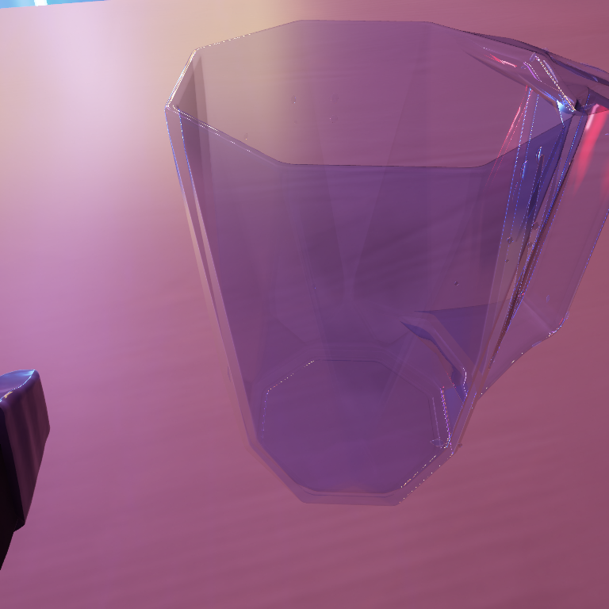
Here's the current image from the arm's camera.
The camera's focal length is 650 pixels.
Give the range difference of point (591, 434) relative to point (423, 543).
Answer:
About 2.7 centimeters
camera to point (591, 323) distance pls
Answer:
About 22.8 centimeters
does the clear mug @ (365, 360) exceed 7 centimeters in distance from the camera
(Y/N)
Answer:
Y
Tell me the distance from the viewpoint to point (579, 584).
Answer:
About 15.5 centimeters
does point (607, 389) sit closer to the lens than point (133, 157) does
(Y/N)
Answer:
Y
